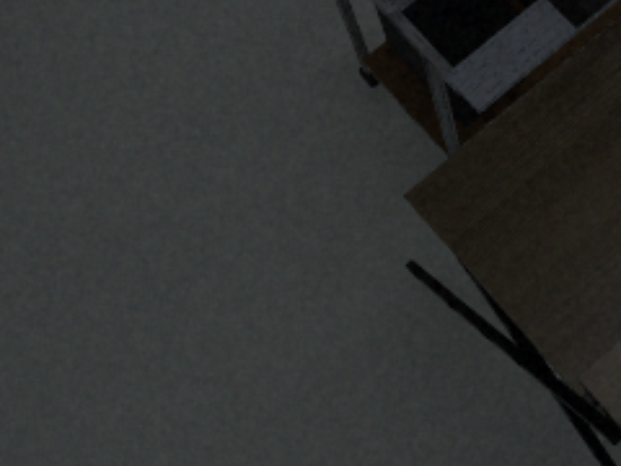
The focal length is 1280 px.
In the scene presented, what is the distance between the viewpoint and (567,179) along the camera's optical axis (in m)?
1.894

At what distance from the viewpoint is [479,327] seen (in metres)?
2.189

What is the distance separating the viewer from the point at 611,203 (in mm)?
1871

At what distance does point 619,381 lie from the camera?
1.669 meters

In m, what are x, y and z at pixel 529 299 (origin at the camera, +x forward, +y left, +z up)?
(1.857, -0.319, -0.097)

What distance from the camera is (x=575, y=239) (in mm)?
1867

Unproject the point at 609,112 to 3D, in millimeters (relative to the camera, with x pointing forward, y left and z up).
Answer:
(1910, -451, 182)

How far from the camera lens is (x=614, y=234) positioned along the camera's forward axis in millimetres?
1858

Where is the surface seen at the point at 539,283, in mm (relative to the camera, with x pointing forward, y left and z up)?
(1860, -335, -74)

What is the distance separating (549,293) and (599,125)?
10.65 inches

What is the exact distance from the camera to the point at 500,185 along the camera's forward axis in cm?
191.2

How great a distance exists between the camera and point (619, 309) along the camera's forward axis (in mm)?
1827

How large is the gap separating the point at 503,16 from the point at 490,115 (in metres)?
0.312

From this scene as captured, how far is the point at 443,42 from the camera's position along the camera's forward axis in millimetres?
2260
